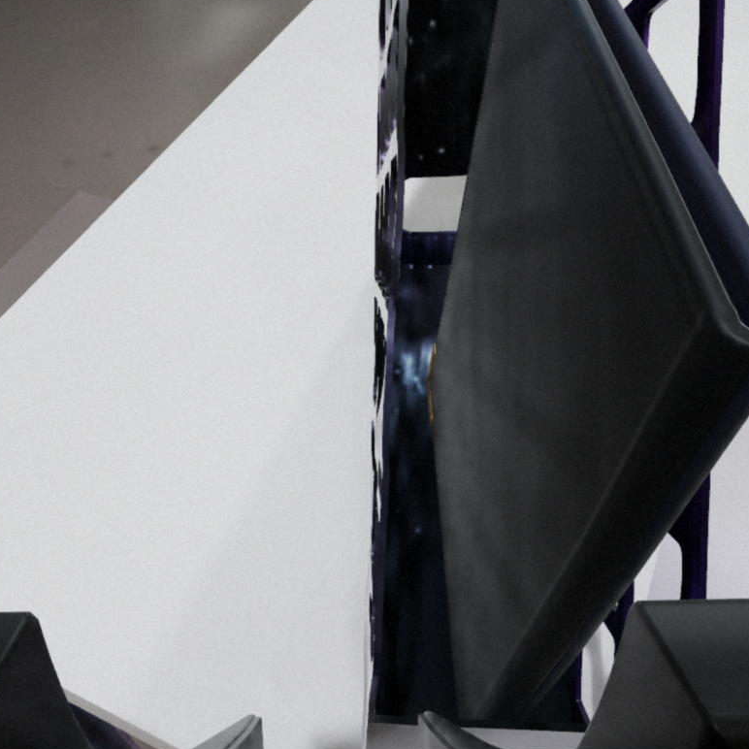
Report the distance the spot at pixel x=280, y=495 lies ahead of the fingertips along the gripper's heading.
1. 160 millimetres 2. 322 millimetres
1.
Which way, and how far, should the hand shift sideways to be centered on the spot at pixel x=423, y=630?
1. 31 millimetres left 2. 31 millimetres right
2.
L/R offset to the spot at pixel x=280, y=495 from the tips?
1. 23 millimetres left 2. 23 millimetres right
1.
Would moving the gripper 160 millimetres in its pointing direction leave it still before the spot at pixel x=423, y=630?
1. No 2. Yes
1.
